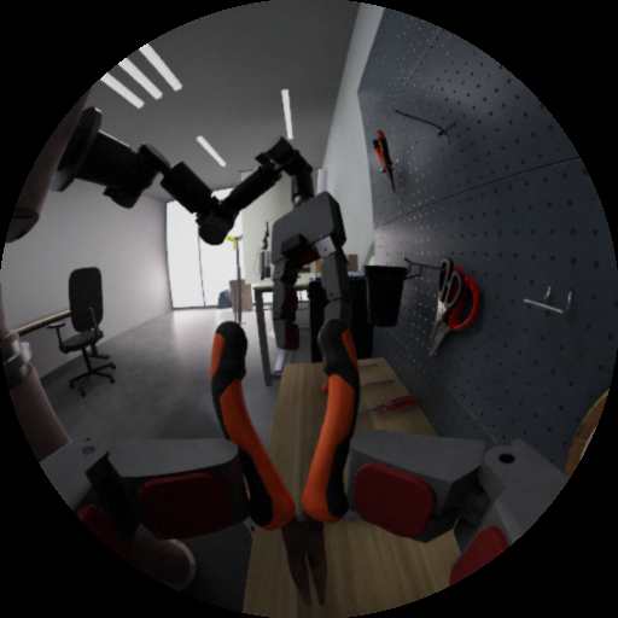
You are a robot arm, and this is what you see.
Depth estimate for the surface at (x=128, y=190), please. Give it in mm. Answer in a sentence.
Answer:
From where the picture was taken, the surface at (x=128, y=190) is about 320 millimeters away.
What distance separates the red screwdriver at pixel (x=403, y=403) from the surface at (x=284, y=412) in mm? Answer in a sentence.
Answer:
The Euclidean distance from the red screwdriver at pixel (x=403, y=403) to the surface at (x=284, y=412) measures 243 millimeters.
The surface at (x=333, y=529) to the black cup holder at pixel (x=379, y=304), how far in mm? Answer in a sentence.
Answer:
The Euclidean distance from the surface at (x=333, y=529) to the black cup holder at pixel (x=379, y=304) measures 373 millimeters.
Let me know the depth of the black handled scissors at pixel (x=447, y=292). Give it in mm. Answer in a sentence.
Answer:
In this image, the depth of the black handled scissors at pixel (x=447, y=292) is roughly 252 millimeters.
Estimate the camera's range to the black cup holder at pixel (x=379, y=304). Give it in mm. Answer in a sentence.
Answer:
The black cup holder at pixel (x=379, y=304) sits 392 millimeters from the camera.
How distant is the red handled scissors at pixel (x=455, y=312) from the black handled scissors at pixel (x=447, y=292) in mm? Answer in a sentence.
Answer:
The straight-line distance between the black handled scissors at pixel (x=447, y=292) and the red handled scissors at pixel (x=455, y=312) is 33 millimeters.
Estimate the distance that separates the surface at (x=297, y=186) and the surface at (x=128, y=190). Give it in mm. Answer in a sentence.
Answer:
Measured point to point, the surface at (x=297, y=186) and the surface at (x=128, y=190) are 409 millimeters apart.
